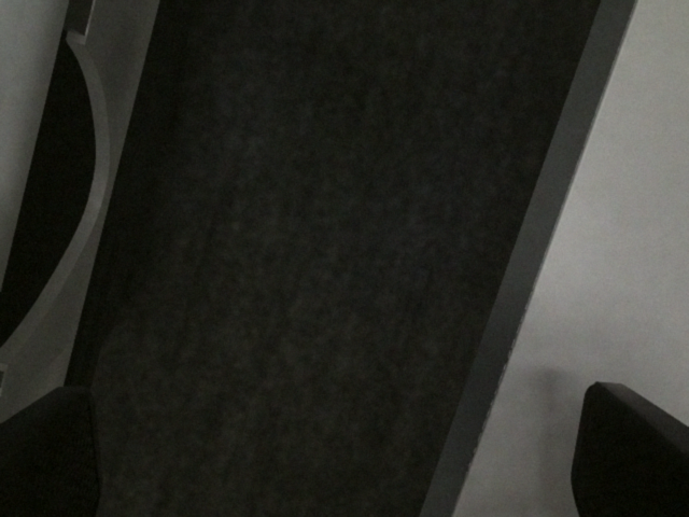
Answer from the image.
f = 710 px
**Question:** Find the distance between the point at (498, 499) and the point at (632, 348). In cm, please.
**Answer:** Approximately 4.2 centimetres.

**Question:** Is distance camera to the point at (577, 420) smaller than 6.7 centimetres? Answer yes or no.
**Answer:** No.

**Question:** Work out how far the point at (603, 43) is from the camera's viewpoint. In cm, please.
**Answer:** Approximately 14.4 centimetres.

